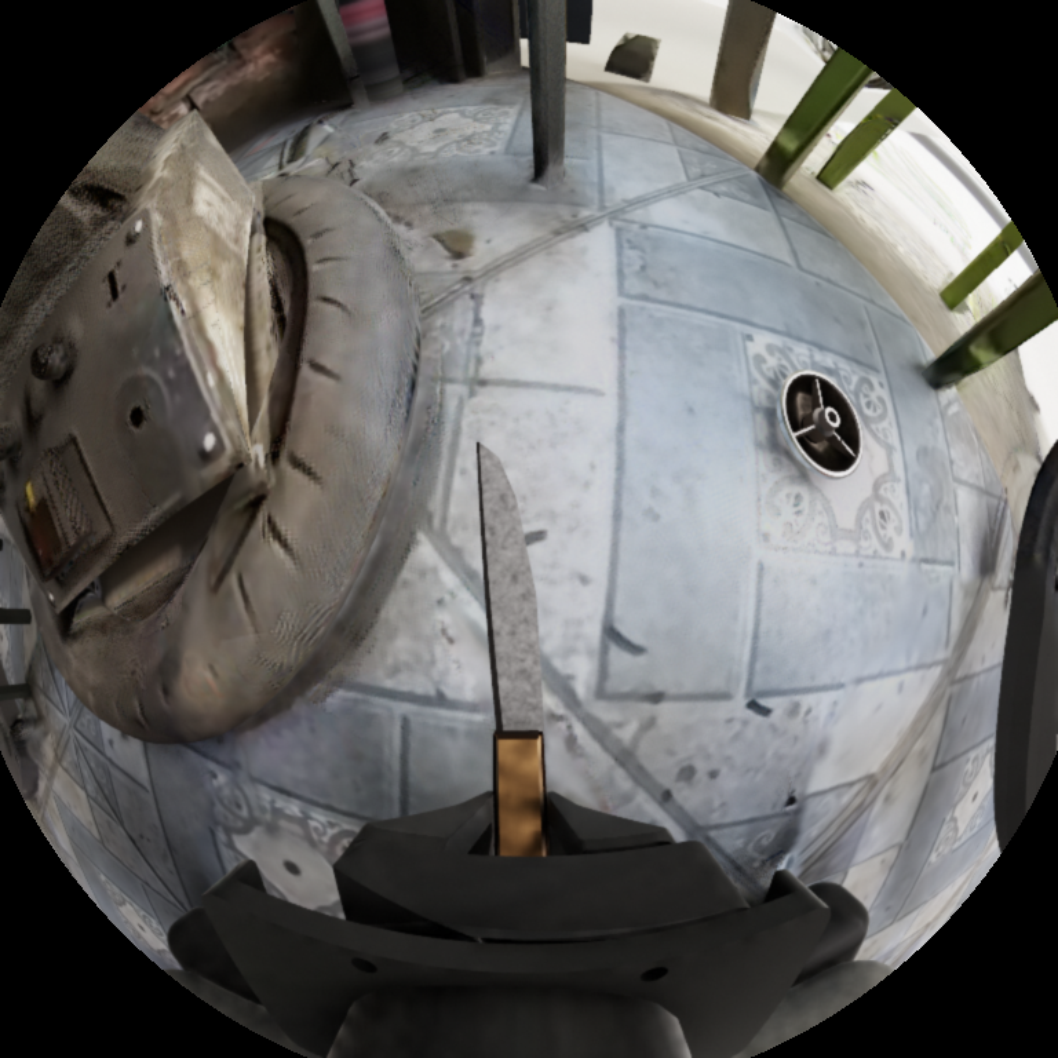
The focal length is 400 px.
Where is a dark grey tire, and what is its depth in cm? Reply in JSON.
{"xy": [327, 463], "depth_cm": 14.3}
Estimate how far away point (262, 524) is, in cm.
13.3
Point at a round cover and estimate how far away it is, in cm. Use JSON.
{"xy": [809, 436], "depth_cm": 20.8}
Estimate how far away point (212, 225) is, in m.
0.109
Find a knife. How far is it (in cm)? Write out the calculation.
Location: (504, 624)
Edge pixels: (489, 650), (539, 648)
Apparent span = √((539 − 489)² + (650 − 648)²) = 50 px
Physical span ≈ 1.7 cm
Distance = focal length × physical span ÷ apparent span = 400 × 1.7 ÷ 50 = 13.6 cm
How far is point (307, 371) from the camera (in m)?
0.141
